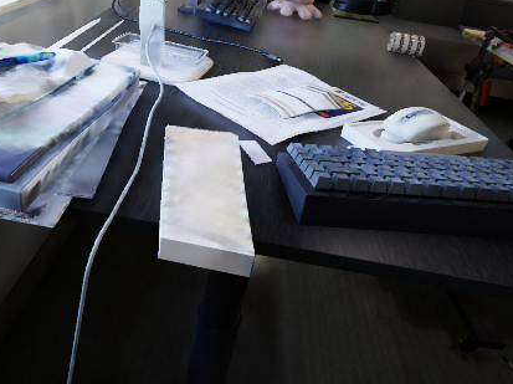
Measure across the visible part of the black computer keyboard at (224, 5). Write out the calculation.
True size ≈ 16.2 cm
Opposite edges: (204, 2), (260, 12)
Size in pixels = √((260 − 204)² + (12 − 2)²) = 57 px
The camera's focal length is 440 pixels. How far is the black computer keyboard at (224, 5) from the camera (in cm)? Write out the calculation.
Distance = focal length × true size / size in pixels = 440 × 16.2 / 57 = 125.1 cm
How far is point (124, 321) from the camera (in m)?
1.204
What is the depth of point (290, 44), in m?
1.061
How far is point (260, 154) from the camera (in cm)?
55.4
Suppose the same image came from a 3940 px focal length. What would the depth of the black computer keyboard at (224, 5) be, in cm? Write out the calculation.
Distance = focal length × true size / size in pixels = 3940 × 16.2 / 57 = 1119.8 cm
